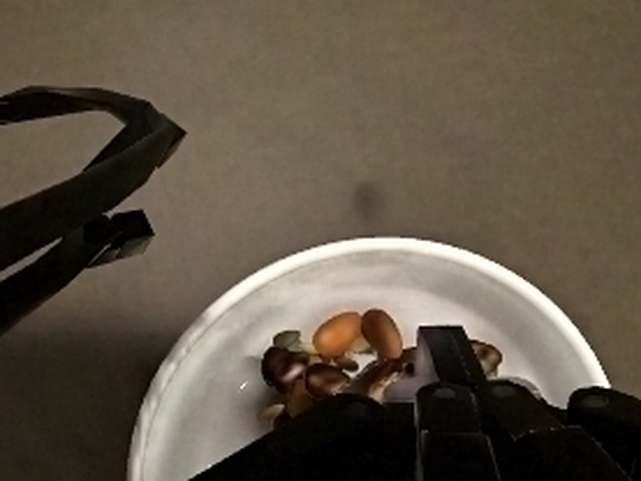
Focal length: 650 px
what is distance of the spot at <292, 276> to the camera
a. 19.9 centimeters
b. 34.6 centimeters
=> a
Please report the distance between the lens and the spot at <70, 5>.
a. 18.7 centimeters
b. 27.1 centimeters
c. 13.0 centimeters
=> b
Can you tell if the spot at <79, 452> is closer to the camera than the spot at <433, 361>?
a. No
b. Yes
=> a
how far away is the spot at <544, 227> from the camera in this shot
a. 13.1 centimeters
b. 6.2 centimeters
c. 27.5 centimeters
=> c
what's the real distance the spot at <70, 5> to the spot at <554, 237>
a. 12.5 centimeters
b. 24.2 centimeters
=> b
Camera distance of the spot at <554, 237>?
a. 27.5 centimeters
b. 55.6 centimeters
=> a
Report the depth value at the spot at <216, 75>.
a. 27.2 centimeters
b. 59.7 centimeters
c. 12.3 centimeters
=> a
